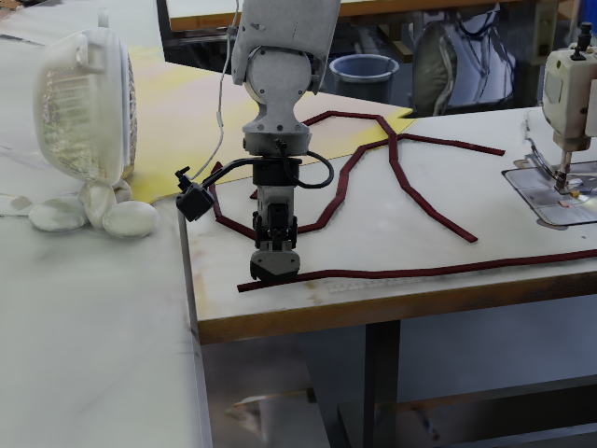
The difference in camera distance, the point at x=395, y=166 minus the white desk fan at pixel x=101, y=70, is 0.24 m.
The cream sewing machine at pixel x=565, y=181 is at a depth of 1.29 m.
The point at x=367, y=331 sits 1.45 m from the camera.
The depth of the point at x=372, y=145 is 1.42 m.
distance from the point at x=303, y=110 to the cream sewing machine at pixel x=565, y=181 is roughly 0.51 m
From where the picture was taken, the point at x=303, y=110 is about 1.57 m away.
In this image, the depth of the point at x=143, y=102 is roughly 1.63 m.
